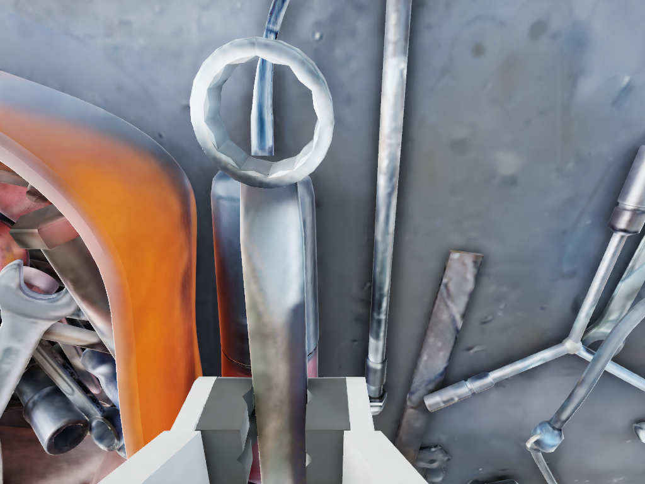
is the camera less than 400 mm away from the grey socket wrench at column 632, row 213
Yep

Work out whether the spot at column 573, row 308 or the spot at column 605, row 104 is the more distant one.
The spot at column 573, row 308

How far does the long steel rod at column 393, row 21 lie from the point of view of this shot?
~163 mm

